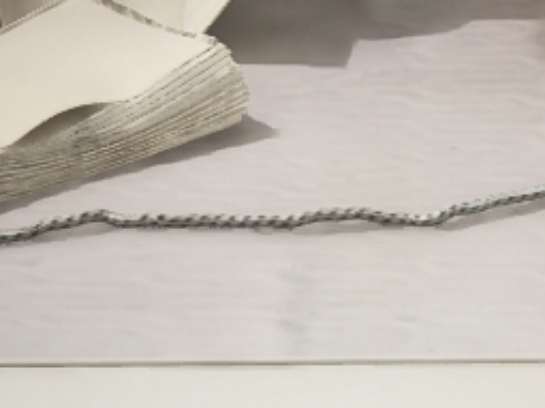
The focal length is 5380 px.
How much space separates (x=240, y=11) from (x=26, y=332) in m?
0.461

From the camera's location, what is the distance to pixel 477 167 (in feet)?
8.522

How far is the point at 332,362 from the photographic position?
237.0 cm

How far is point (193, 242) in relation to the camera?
2510 millimetres

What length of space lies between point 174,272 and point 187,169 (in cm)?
13.8

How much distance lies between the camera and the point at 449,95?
2699mm

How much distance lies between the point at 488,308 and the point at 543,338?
0.145 ft

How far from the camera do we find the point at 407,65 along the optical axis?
2744 millimetres

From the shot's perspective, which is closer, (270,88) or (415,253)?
(415,253)

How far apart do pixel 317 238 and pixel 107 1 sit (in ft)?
0.829

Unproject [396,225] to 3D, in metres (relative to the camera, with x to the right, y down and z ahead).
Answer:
(0.058, 0.010, 2.526)

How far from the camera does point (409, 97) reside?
106.18 inches

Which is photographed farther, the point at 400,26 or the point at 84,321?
the point at 400,26

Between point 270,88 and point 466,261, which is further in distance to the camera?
point 270,88

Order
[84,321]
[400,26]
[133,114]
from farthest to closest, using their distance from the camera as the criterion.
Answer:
[400,26]
[133,114]
[84,321]

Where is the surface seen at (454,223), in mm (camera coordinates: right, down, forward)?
(85, 9, 2526)

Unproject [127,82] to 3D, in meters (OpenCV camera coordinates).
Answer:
(-0.071, -0.059, 2.624)

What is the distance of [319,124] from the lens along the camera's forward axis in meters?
2.661

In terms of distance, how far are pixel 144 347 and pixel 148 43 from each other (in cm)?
30.6

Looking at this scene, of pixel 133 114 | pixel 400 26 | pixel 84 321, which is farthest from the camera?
pixel 400 26

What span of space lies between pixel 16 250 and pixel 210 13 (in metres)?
0.291

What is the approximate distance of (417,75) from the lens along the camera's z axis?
2.728m

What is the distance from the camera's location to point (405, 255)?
248.8 cm
